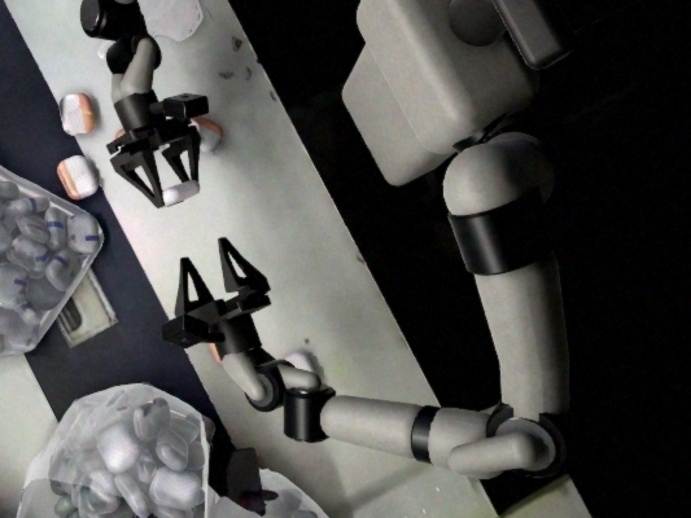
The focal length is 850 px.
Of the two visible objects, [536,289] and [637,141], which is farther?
[637,141]

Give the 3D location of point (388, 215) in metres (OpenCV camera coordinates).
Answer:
(0.094, -0.096, 1.882)

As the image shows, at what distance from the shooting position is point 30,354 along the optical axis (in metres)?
1.20

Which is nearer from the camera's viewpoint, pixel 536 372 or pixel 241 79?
pixel 536 372

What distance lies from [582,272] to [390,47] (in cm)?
139.6

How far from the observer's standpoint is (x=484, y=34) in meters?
0.82

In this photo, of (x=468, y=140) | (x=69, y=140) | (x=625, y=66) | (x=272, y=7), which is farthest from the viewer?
(x=272, y=7)

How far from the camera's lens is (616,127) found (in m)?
2.21

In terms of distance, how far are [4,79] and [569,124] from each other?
1.44 metres

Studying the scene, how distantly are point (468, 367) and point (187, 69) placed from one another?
1.10m

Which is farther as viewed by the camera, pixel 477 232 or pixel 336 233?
pixel 336 233

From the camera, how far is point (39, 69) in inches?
49.08

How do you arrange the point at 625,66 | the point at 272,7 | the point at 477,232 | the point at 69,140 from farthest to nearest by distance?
the point at 272,7 > the point at 625,66 > the point at 69,140 > the point at 477,232

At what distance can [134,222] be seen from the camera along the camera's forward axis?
1.24 meters

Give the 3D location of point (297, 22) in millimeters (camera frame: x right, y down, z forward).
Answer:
(-119, -584, 2103)

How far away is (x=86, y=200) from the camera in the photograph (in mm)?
1236

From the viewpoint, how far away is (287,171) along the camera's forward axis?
128.8 cm

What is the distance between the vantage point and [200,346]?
4.056 ft

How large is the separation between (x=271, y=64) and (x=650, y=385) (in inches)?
48.40

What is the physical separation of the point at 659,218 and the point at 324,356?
127.6 centimetres

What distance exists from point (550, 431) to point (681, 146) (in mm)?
1604

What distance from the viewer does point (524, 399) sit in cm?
84.5

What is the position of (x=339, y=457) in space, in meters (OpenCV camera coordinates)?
(-0.010, 0.292, 1.251)
